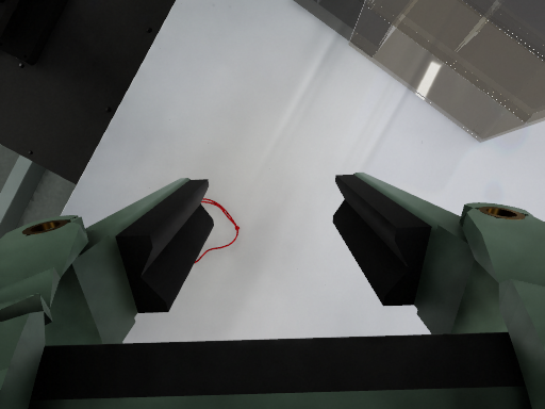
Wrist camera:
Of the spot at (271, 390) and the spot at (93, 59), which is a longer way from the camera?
The spot at (93, 59).

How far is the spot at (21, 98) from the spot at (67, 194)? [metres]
0.487 m.

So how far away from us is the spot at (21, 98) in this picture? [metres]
0.496 m.

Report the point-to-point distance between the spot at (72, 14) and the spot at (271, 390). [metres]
0.766 m.

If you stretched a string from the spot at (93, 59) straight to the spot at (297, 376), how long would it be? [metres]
0.687 m.

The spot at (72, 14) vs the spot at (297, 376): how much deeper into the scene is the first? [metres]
0.475 m.

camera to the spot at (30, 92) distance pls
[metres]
0.496 m.

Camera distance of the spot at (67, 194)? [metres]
0.877 m.

